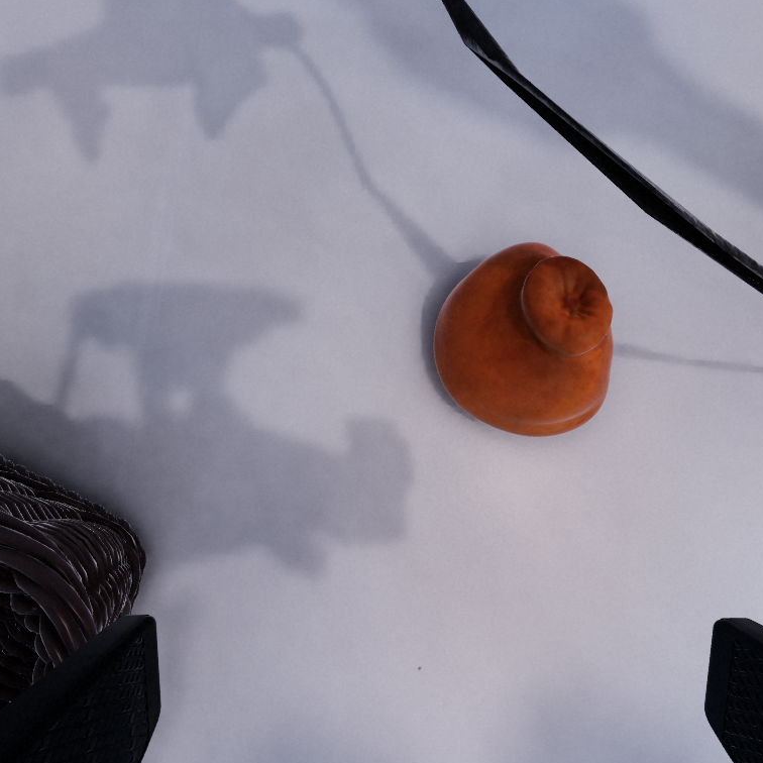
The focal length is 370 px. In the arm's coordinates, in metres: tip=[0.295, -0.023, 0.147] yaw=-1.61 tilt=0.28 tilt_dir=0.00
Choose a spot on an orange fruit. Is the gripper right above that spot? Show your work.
Orange fruit: pixel (515, 345)
Going straight down, the gripper lands at: (395, 499)
Gap right in the picture ≈ 0.048 m
Gap up in the picture ≈ 0.072 m
Picture right, in the arm's axes = (cos(yaw), sin(yaw)) = (cos(-1.61), sin(-1.61)) = (-0.039, -0.999)
Picture up, in the arm's axes = (-sin(yaw), cos(yaw)) = (0.999, -0.039)
Move = gap right * picture right + gap up * picture up = 0.048 * (-0.039, -0.999) + 0.072 * (0.999, -0.039) = (0.070, -0.051) m
Goal = tip + move = (0.295, -0.023) + (0.070, -0.051) = (0.365, -0.074) m
Distance to move = sqrt(0.070^2 + (-0.051)^2) = 0.087 m
Lined up (within 0.02 m)? 0.087 >= 0.02, so no
